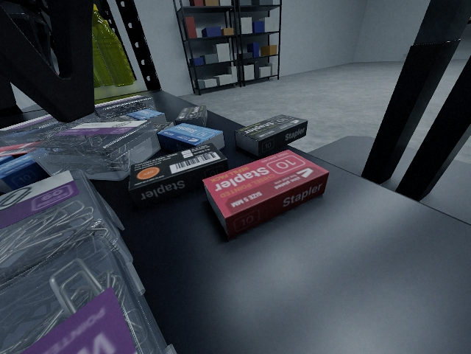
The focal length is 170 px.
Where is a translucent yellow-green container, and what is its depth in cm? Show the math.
Location: (120, 70)
Opposite edges: (99, 50), (117, 42)
Span in the image = √((117 − 99)² + (50 − 42)²) = 20 px
Physical span ≈ 8.1 cm
Depth = focal length × physical span ÷ span in the image = 170 × 8.1 ÷ 20 = 68.8 cm
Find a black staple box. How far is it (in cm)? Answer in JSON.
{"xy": [254, 138], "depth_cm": 11.4}
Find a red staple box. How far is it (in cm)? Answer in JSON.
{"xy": [257, 188], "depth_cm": 7.2}
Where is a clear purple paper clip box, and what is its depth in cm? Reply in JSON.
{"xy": [104, 108], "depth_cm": 19.9}
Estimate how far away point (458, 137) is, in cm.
35.2
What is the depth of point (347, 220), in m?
0.070
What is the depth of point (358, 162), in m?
0.641
